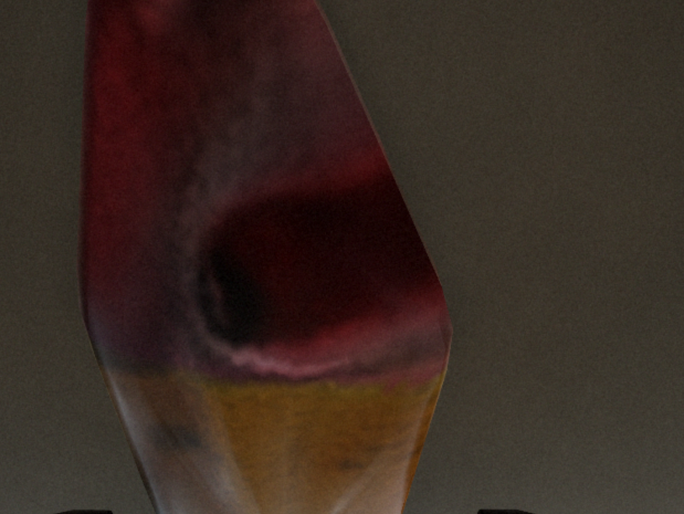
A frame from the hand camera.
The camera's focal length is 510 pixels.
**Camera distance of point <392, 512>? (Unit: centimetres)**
Approximately 6.7 centimetres

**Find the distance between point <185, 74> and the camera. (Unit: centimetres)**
Approximately 3.5 centimetres

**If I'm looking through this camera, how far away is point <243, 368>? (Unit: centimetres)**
Approximately 4.8 centimetres

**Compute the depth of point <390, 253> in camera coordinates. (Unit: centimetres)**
Approximately 4.4 centimetres

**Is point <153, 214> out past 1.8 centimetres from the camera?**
Yes

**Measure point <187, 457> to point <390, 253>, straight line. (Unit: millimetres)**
Approximately 35 millimetres

